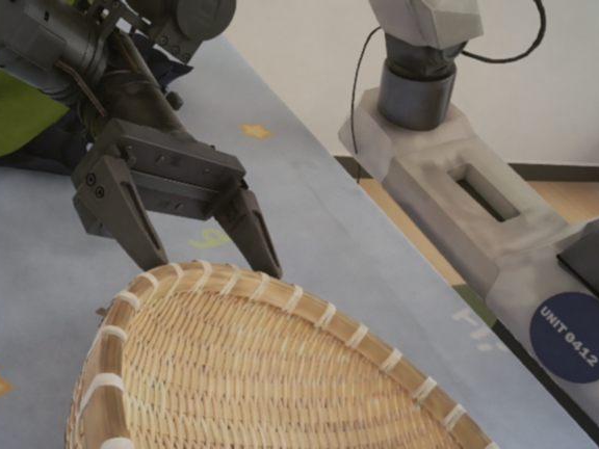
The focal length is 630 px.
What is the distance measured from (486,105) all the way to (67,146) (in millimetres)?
1492

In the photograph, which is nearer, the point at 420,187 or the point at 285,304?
the point at 285,304

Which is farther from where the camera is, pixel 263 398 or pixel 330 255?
pixel 330 255

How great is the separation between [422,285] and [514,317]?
88 millimetres

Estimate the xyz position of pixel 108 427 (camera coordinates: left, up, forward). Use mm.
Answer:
(61, -65, 202)

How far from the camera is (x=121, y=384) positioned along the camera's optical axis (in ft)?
0.722

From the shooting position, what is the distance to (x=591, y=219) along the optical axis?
62.7cm

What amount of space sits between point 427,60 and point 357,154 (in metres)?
0.138

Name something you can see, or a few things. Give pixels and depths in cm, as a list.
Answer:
- woven basket (107,381): 21.6 cm

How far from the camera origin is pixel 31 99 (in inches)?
20.05

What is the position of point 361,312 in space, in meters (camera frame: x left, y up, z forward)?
(-0.052, -0.074, 0.536)

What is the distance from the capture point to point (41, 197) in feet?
1.649

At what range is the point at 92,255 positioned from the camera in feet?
1.549

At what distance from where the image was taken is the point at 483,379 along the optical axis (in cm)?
51.8

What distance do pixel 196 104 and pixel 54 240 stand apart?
0.310 meters

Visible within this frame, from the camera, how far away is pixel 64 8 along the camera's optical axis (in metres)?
0.378

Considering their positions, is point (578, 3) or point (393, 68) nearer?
point (393, 68)

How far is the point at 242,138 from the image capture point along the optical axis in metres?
0.708
